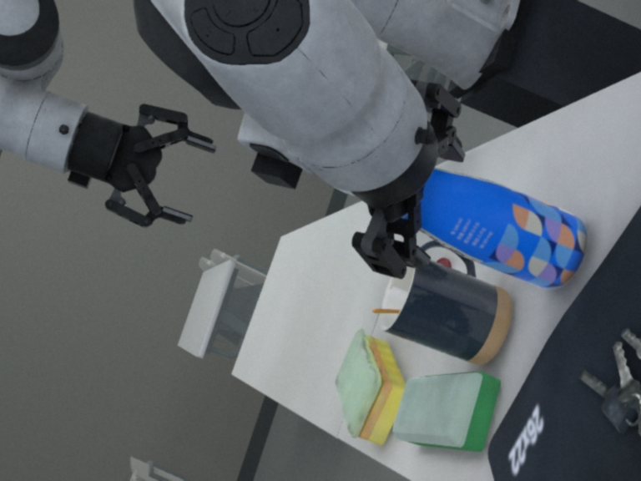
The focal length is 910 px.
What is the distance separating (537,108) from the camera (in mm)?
1204

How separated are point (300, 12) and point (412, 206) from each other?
0.808 feet

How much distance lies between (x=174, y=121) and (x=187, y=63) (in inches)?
24.09

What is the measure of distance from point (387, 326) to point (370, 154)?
33.4cm

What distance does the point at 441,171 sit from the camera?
738 millimetres

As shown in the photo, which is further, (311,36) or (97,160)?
(97,160)

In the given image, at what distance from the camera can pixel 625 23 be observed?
1.192 metres

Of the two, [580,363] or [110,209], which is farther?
[110,209]

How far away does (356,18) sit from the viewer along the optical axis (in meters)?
0.496

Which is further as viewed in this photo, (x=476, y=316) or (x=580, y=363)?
(x=476, y=316)

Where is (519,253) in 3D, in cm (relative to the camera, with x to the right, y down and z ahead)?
(16.1, 1.0, 73.3)

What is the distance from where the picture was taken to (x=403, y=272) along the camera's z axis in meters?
0.694

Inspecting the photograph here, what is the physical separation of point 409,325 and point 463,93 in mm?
541

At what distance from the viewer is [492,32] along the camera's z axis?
1.147 meters

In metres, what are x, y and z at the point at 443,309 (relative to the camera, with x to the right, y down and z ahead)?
(0.112, 0.062, 0.821)

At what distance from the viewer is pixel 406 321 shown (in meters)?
0.822

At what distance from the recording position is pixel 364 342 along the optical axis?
1.129m
